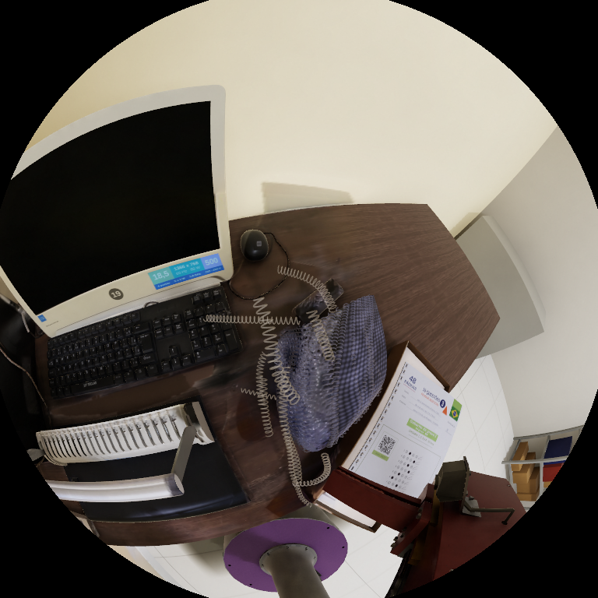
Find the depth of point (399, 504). Close to 87 millimetres.
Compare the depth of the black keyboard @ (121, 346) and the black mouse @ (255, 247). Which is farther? I'd go with the black mouse.
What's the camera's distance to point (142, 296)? Roughly 313 millimetres.
